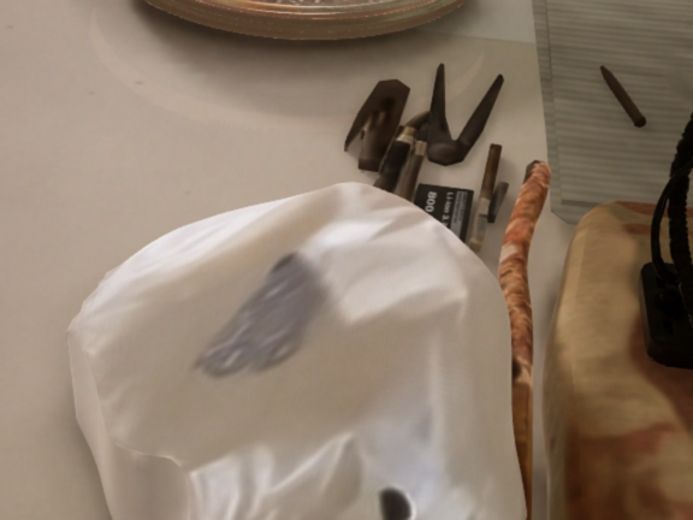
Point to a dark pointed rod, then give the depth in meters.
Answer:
[634, 117], 0.933 meters

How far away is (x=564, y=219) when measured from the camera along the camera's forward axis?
85.0 cm

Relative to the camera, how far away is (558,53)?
100.7 centimetres

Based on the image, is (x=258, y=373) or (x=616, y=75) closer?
(x=258, y=373)

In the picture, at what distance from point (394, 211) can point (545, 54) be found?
16.27 inches

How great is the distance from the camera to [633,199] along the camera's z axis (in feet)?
2.840

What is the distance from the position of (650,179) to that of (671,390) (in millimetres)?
267

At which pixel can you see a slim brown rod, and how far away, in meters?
(493, 164), 0.879 meters

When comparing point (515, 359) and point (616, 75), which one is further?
point (616, 75)

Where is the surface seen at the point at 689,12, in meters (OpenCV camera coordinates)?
(0.278, -0.200, 1.074)

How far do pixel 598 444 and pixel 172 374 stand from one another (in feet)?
0.658

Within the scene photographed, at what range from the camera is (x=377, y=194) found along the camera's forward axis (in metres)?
0.657

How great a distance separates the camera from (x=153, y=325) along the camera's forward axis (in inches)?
24.96

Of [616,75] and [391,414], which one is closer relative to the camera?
[391,414]

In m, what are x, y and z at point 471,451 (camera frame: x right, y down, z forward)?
(0.054, 0.083, 0.577)

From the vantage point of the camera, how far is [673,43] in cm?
103.2

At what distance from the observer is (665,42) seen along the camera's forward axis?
40.64 inches

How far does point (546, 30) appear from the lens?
1042 millimetres

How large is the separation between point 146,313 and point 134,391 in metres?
0.044
